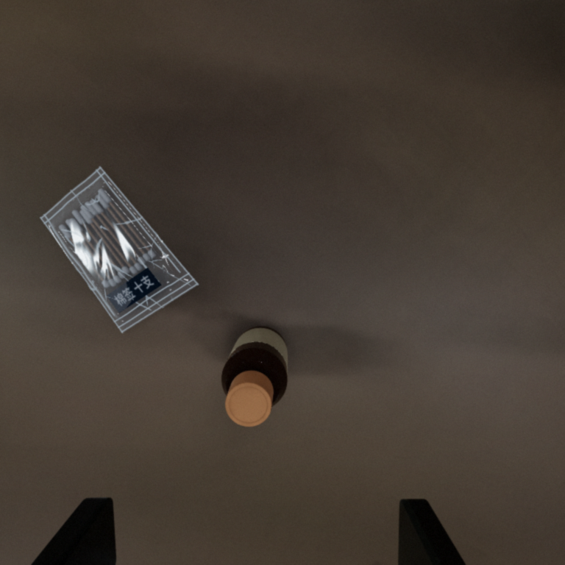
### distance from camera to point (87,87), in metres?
approx. 0.234 m

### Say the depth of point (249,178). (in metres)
approx. 0.241 m

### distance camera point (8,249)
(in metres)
approx. 0.251 m

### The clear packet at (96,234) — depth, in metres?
approx. 0.239 m

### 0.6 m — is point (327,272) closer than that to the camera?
yes

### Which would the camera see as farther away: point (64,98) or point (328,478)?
point (328,478)

